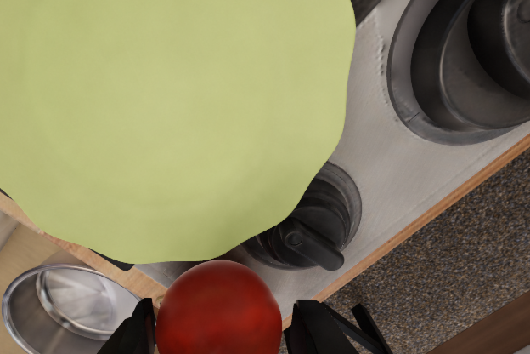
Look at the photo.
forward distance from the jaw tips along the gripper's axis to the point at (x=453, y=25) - 0.3 inches
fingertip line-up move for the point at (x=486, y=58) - 2.8 inches to the right / 3.6 inches up
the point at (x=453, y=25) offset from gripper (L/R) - 2.4 inches to the right
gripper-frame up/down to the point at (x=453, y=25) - 3.9 inches up
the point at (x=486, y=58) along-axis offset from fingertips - 0.2 inches
